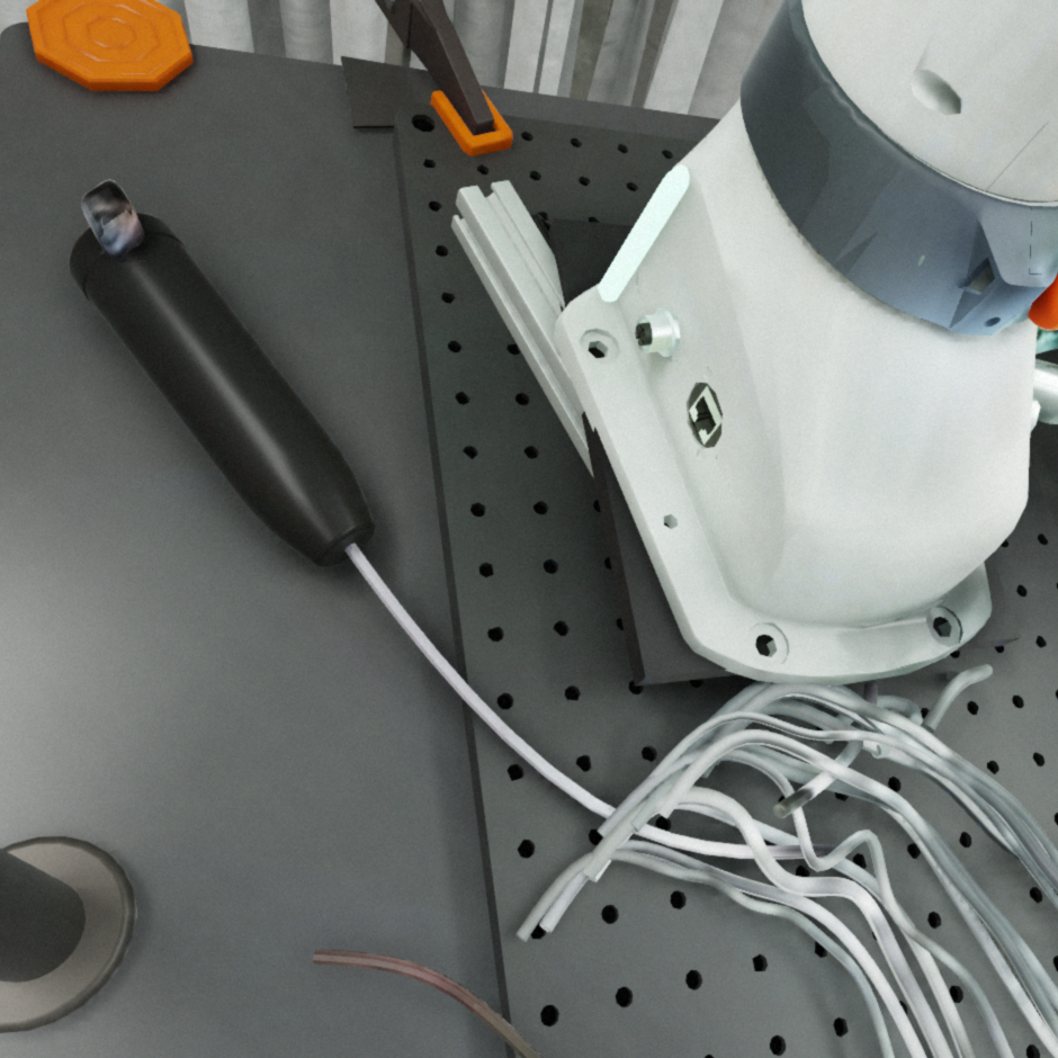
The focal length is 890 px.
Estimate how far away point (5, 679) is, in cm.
28.5
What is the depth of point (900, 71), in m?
0.230
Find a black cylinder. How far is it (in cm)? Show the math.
Pixel: (321, 526)
Opposite edges: (81, 201), (346, 546)
Apparent span = sqrt((346 - 81)^2 + (546 - 201)^2) = 435 px
Physical span: about 15.0 cm
Depth = focal length * physical span / apparent span = 890 * 15.0 / 435 = 30.7 cm
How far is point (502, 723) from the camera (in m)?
0.309
